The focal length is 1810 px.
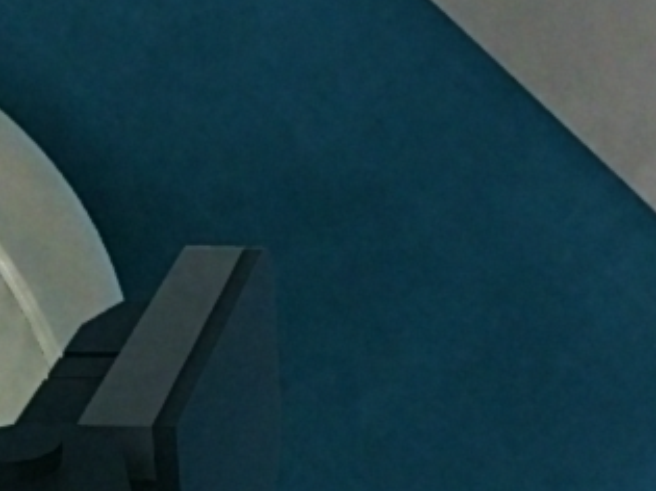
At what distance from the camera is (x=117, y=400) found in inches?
5.02

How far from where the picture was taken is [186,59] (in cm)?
28.2

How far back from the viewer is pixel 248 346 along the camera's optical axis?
14.8 cm

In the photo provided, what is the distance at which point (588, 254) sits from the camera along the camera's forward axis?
0.895ft

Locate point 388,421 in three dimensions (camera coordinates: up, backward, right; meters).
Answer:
(-0.028, -0.294, 0.010)

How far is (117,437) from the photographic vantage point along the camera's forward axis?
124mm

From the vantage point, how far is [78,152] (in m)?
0.294

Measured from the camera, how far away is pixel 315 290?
28.9 cm

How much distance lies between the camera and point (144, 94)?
28.6 cm

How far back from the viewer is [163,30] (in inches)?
11.07

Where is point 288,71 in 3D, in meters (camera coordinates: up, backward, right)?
(0.026, -0.277, -0.006)

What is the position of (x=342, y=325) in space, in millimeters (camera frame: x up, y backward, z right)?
(-13, -290, 2)
